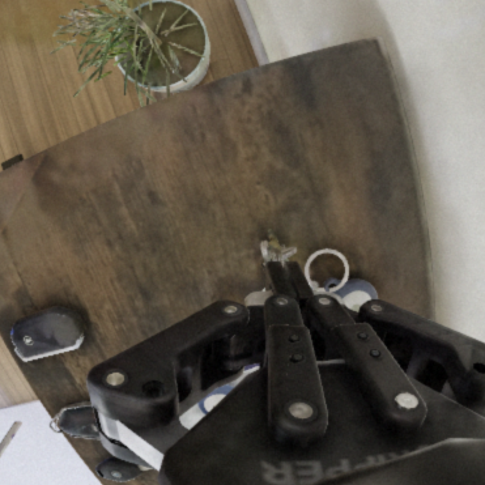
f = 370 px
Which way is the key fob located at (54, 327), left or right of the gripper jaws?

Left, judging by the image.

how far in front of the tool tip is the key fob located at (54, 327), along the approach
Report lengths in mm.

Something like 61 mm.

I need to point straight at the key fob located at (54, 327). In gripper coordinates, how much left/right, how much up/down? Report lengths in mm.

The gripper should go 152 mm left and 74 mm down.

